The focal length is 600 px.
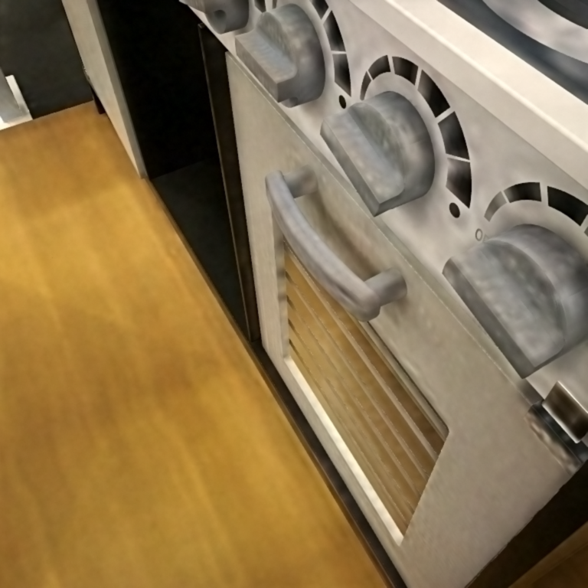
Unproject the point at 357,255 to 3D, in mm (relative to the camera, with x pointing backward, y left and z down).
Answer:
(-294, -32, -19)

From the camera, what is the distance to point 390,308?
285 mm

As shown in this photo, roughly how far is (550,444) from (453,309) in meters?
0.060

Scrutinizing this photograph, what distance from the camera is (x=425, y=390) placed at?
0.940 ft

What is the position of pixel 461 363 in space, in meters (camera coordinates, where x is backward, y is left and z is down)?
(-0.243, -0.068, 0.028)

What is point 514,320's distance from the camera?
0.532 feet

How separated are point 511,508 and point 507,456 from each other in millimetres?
31

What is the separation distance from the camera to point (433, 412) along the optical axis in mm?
306

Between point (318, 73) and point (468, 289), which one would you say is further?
point (318, 73)

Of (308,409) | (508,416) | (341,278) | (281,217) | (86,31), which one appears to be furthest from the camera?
(86,31)

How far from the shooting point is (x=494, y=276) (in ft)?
0.553

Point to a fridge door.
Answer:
(106, 77)

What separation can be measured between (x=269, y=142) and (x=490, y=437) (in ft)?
0.661

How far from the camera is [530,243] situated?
0.159m

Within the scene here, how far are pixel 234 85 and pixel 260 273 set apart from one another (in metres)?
0.172

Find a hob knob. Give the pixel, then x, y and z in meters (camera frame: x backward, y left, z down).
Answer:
(527, 265), at (-0.157, -0.062, -0.008)

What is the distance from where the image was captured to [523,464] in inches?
9.07

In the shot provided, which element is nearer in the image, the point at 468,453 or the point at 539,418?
the point at 539,418

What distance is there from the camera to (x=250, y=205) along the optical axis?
436mm
